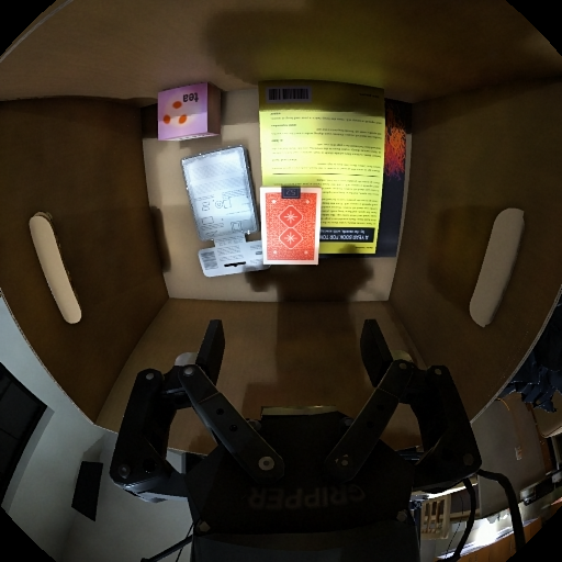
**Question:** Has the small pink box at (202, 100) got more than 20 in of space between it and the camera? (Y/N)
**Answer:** N

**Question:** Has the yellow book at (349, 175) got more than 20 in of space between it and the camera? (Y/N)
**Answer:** N

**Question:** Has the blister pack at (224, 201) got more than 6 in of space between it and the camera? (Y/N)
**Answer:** Y

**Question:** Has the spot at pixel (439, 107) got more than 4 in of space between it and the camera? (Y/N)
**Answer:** Y

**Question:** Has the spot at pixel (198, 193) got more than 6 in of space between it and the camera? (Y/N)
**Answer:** Y

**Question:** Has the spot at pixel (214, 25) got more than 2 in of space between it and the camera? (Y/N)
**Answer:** Y

